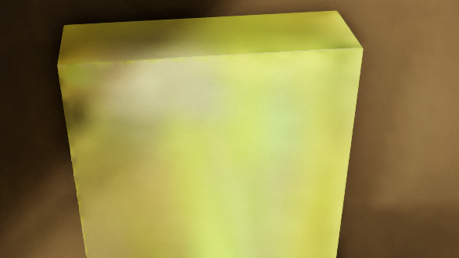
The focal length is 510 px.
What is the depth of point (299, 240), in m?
0.101
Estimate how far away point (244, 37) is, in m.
0.088
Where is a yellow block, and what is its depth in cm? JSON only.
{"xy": [177, 192], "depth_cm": 9.5}
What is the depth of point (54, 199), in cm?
12.3
